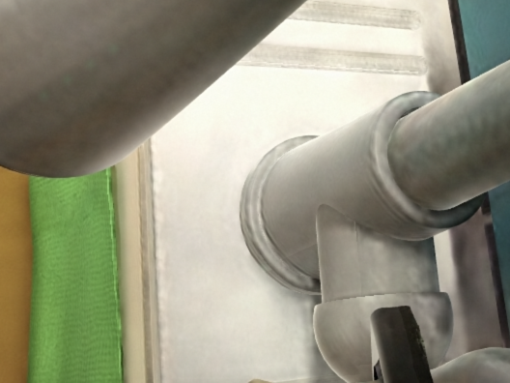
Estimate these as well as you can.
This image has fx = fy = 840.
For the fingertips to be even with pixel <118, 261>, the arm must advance 12.6 cm.
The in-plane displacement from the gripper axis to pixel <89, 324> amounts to 11.0 cm to the left and 3.9 cm down.
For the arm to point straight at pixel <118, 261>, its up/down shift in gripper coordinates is 1.8 cm down.
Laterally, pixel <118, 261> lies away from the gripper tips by 10.0 cm to the left.
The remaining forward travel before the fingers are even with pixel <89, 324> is 12.3 cm.
